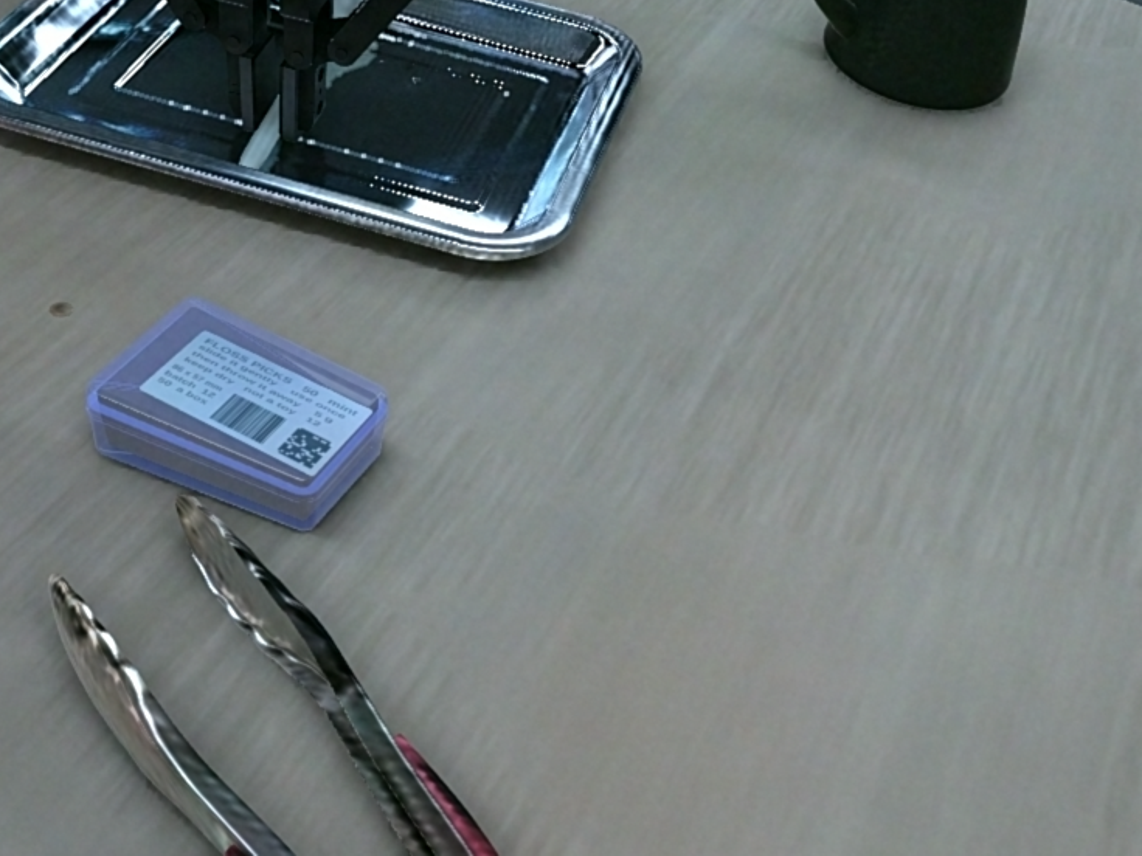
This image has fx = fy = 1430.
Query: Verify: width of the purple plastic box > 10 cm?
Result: no
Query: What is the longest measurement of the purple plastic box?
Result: 8.5 cm
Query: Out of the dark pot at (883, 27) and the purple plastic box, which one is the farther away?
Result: the dark pot
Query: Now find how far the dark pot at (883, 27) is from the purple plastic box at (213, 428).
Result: 39.6 cm
